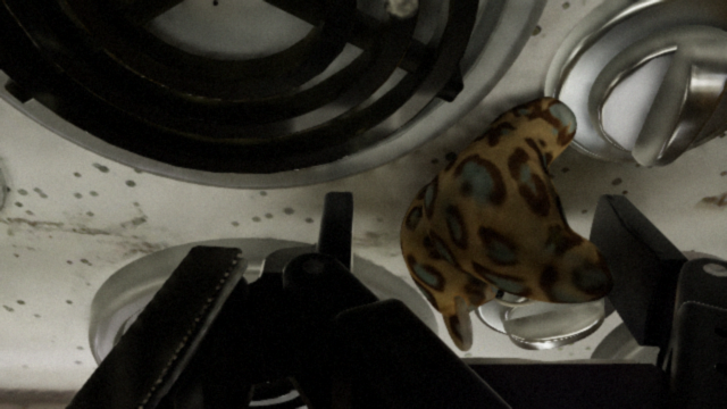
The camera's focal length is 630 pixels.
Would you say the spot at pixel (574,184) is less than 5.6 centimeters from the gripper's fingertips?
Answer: Yes.
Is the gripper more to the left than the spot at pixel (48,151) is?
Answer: No.
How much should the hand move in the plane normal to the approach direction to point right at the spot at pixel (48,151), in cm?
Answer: 11.5 centimeters left, 1.6 centimeters up.
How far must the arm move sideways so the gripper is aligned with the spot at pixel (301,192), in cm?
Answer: 4.7 centimeters left.
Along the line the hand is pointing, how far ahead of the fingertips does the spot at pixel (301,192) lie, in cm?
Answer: 1.4 centimeters.
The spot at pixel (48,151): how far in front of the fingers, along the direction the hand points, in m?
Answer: 0.007 meters.
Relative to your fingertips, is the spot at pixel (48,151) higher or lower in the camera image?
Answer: Higher.
